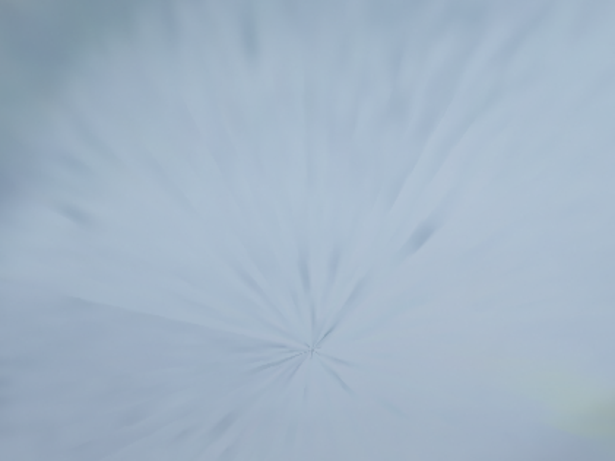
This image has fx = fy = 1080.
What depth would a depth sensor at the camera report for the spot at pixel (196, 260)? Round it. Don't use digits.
Seven centimetres
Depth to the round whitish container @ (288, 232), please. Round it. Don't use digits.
Seven centimetres
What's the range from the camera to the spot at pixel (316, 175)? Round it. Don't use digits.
Seven centimetres
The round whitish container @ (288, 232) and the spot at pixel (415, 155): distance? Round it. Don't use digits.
One centimetre
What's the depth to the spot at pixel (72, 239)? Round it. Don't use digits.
Seven centimetres
